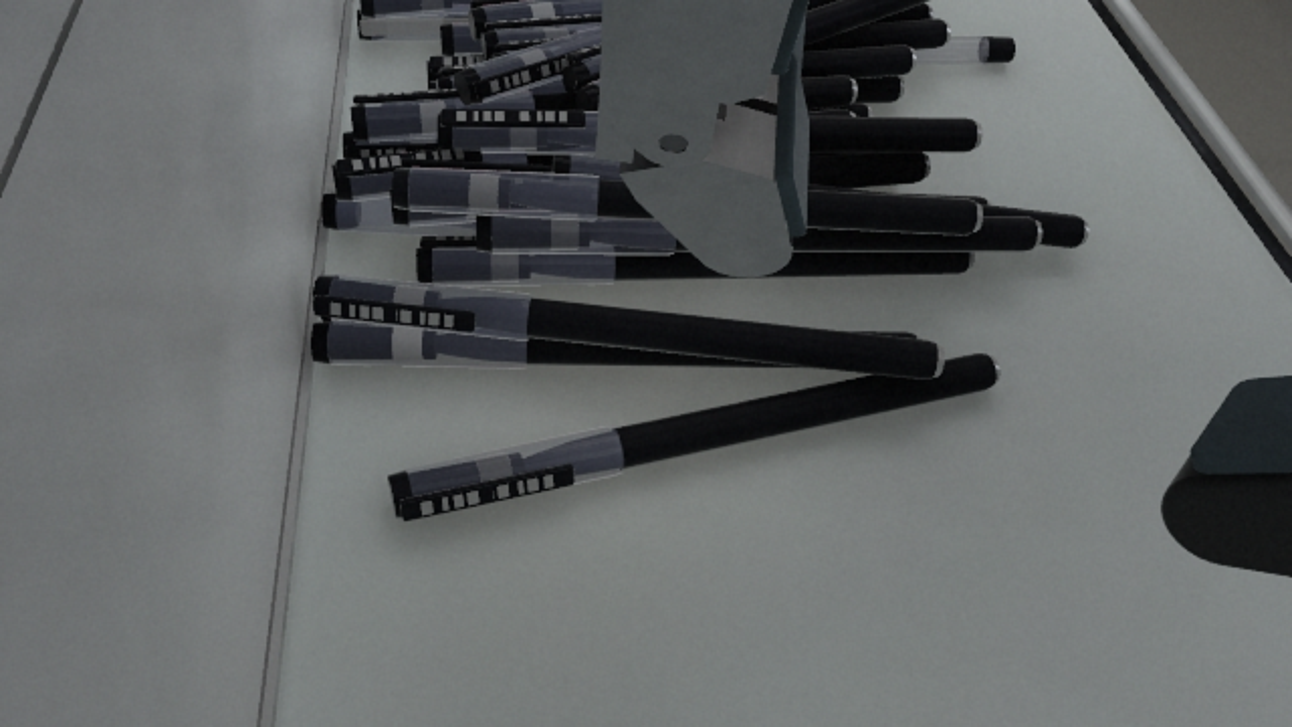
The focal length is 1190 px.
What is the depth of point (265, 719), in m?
0.223
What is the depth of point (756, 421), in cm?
27.4
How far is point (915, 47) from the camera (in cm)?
38.6
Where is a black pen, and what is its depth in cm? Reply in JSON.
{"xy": [776, 410], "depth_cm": 27.6}
